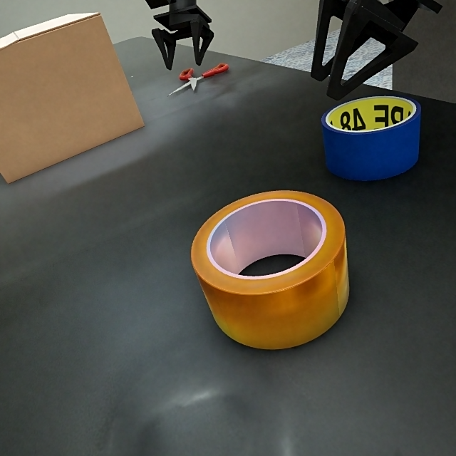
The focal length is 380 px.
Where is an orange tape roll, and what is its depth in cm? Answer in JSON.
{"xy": [219, 258], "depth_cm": 26.8}
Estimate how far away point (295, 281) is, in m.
0.206
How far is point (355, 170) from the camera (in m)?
0.356
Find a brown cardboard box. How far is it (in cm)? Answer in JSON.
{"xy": [40, 78], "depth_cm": 54.9}
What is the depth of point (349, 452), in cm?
18.2
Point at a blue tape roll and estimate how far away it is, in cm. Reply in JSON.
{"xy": [357, 143], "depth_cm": 33.8}
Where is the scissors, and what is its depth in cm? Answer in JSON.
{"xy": [219, 68], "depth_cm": 79.6}
